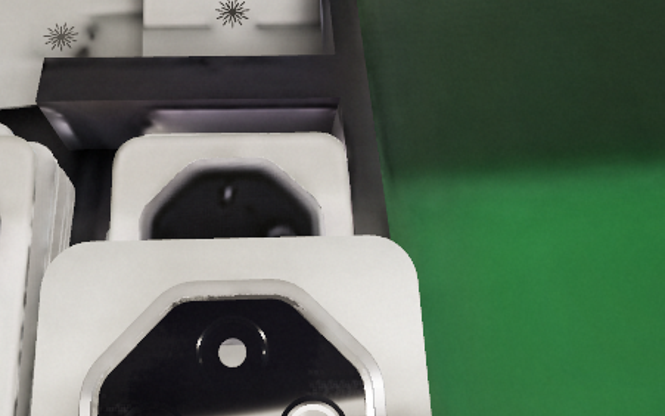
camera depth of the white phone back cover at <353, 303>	4.0 inches
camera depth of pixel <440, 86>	9.7 inches
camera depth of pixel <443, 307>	8.1 inches
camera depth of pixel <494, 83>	9.9 inches
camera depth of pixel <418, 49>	9.9 inches
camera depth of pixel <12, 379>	5.2 inches
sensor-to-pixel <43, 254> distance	6.0 inches
